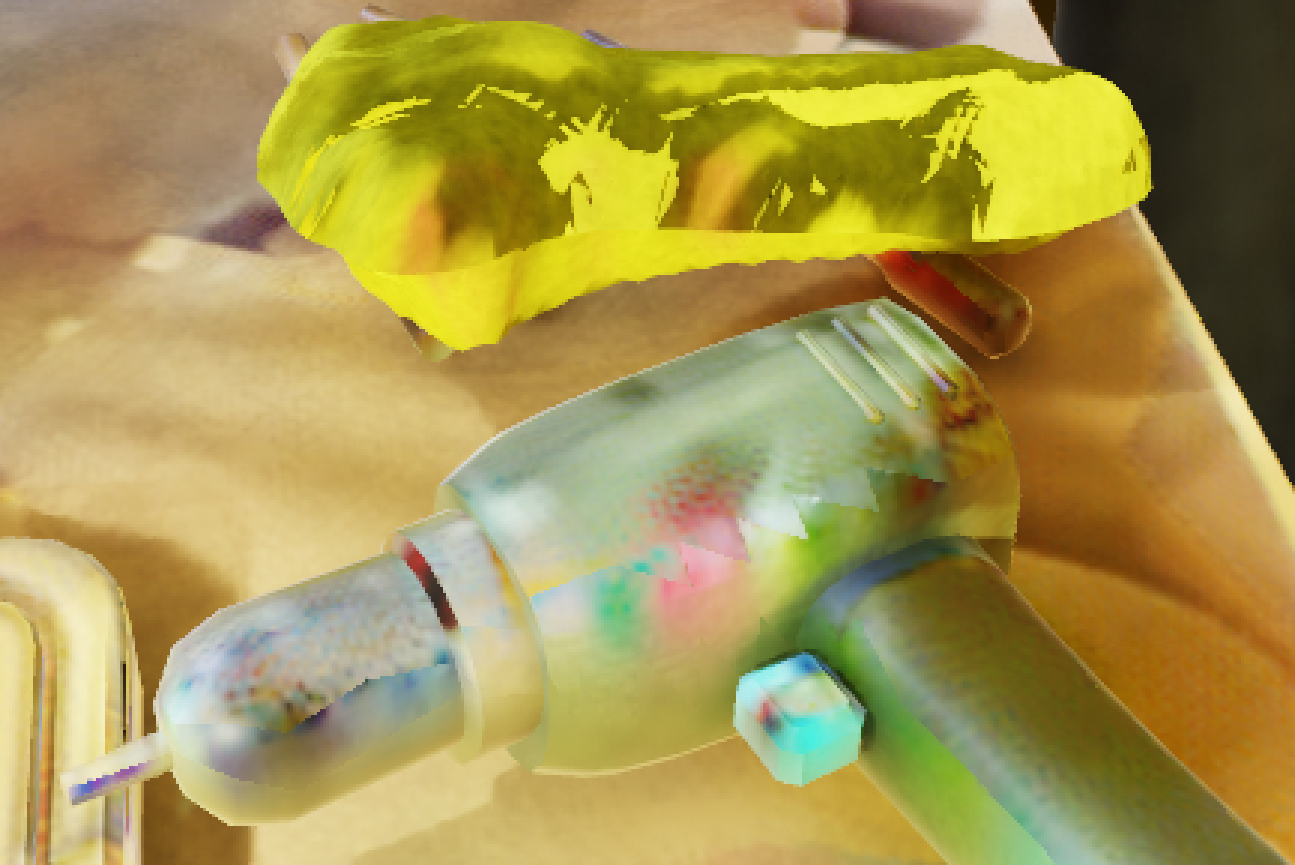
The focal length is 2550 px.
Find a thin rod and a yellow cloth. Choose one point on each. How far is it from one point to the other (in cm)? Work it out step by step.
Thin rod: at (916, 273), depth ≈ 58.2 cm
Yellow cloth: at (494, 178), depth ≈ 53.5 cm
Difference across the image ≈ 9.8 cm
Depth difference = 58.2 − 53.5 = 4.7 cm
Straight-line distance = √(difference across the image² + depth difference²) = √(9.8² + 4.7²) = 10.9 cm
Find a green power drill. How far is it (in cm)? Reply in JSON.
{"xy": [823, 492], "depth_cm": 45.7}
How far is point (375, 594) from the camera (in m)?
0.446
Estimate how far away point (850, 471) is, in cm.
45.9
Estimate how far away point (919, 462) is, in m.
0.464
